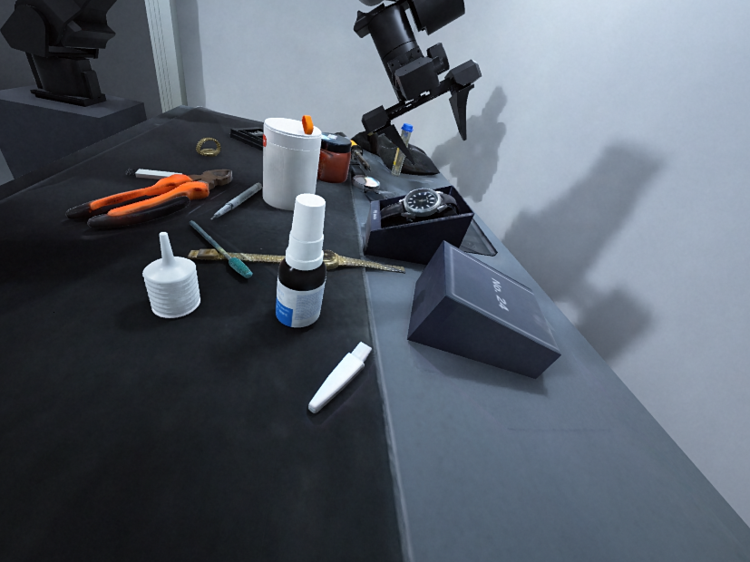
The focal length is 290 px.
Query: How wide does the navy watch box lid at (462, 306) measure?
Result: 4.9 inches
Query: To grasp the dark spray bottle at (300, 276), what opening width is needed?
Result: 1.3 inches
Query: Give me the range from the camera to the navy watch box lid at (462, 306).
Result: 8.6 inches
